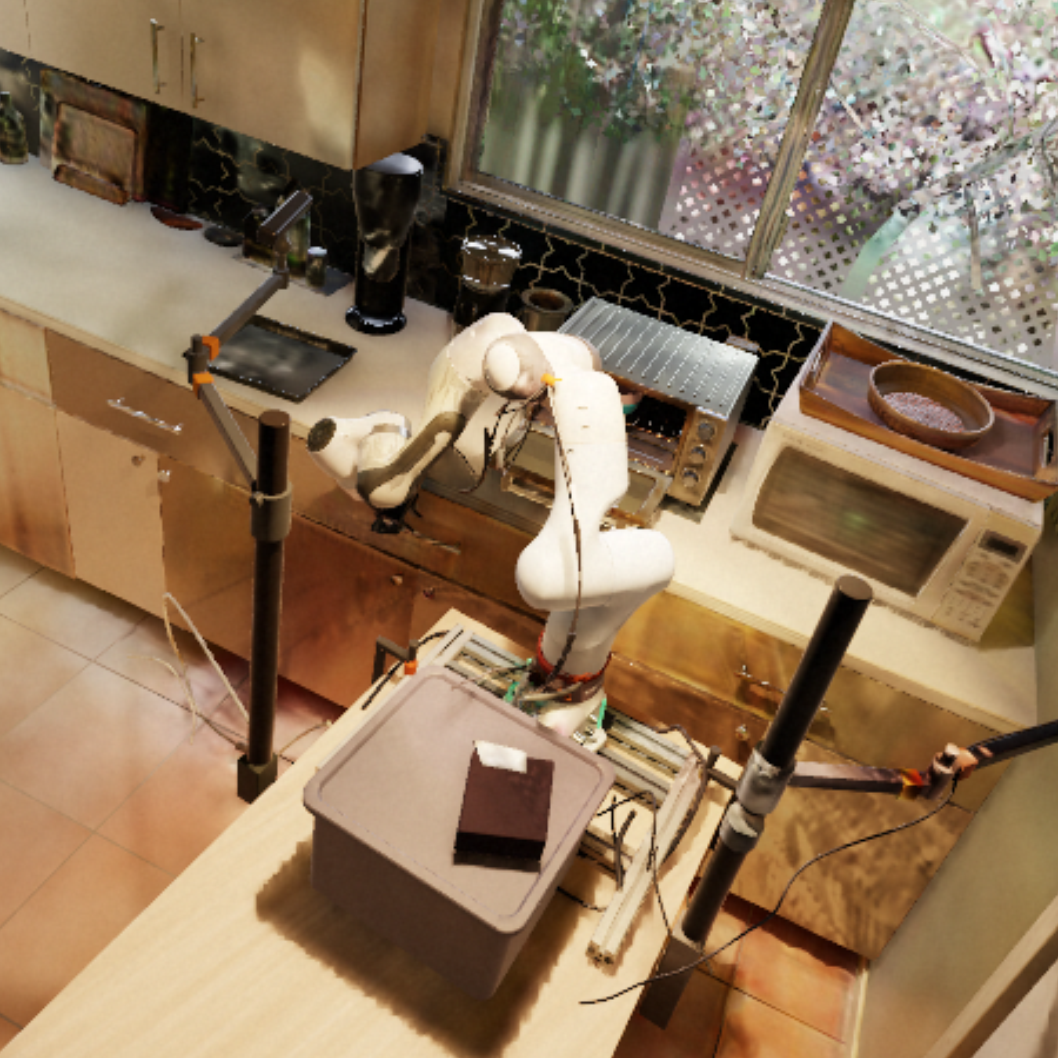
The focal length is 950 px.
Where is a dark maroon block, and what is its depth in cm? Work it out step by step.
Location: (518, 795)
Edge pixels: (497, 855), (518, 750)
Apparent span = √((518 - 497)² + (855 - 750)²) = 107 px
Actual span ≈ 14.0 cm
Distance = focal length × actual span / apparent span = 950 × 14.0 / 107 = 124.3 cm
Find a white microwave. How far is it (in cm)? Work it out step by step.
Location: (934, 565)
Edge pixels: (763, 437), (1010, 585)
Apparent span = √((1010 - 763)² + (585 - 437)²) = 288 px
Actual span ≈ 52.0 cm
Distance = focal length × actual span / apparent span = 950 × 52.0 / 288 = 171.5 cm
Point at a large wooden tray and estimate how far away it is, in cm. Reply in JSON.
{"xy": [1007, 461], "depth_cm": 184.5}
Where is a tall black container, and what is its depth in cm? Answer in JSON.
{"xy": [386, 196], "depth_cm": 215.3}
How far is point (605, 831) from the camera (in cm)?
152.0
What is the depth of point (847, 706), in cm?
182.2
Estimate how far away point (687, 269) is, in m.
2.26
